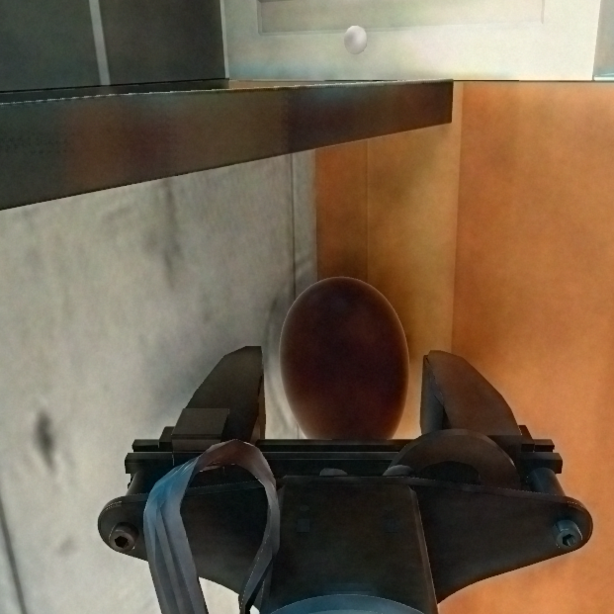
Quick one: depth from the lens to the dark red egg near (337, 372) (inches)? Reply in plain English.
In camera coordinates, the dark red egg near (337, 372) has a depth of 7.6 inches.
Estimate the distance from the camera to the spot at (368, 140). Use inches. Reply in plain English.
In this image, the depth of the spot at (368, 140) is roughly 8.3 inches.
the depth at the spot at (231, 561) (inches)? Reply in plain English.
Relative to the camera, the spot at (231, 561) sits at a depth of 5.8 inches.
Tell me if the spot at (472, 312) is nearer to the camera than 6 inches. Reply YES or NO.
NO
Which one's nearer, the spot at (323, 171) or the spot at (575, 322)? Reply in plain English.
Looking at the spot at (323, 171) and the spot at (575, 322), what sits nearer the lens is the spot at (575, 322).
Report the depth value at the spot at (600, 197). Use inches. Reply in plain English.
The range from the camera to the spot at (600, 197) is 6.9 inches.
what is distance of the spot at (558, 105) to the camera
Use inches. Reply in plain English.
Seen from the camera, the spot at (558, 105) lies at a depth of 6.9 inches.
